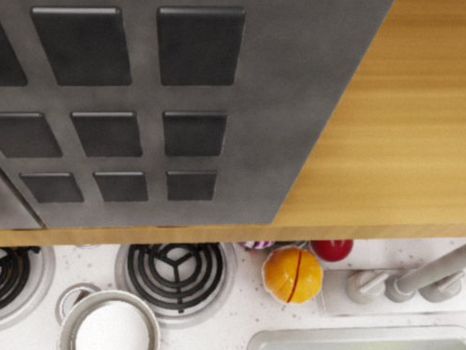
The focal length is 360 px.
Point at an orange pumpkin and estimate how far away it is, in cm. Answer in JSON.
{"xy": [292, 271], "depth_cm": 36.7}
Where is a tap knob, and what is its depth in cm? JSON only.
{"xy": [369, 288], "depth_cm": 35.9}
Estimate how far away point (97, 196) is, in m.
0.105
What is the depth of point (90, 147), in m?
0.082
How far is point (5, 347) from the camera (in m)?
0.377
